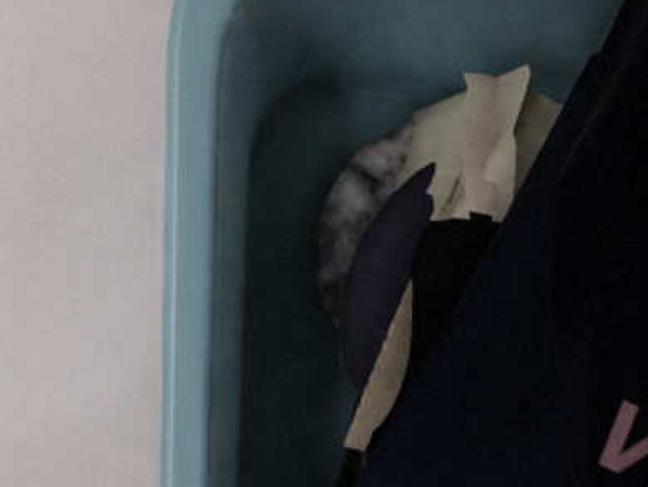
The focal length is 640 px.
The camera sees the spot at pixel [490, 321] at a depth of 15.0 cm.
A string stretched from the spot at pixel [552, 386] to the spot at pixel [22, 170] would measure 17.2 cm.
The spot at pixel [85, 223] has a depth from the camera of 21.6 cm.
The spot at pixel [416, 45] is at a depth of 20.7 cm.
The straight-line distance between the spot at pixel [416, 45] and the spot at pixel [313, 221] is 6.7 cm.
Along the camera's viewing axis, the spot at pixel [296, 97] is 22.8 cm out.
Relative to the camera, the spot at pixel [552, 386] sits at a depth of 13.8 cm.
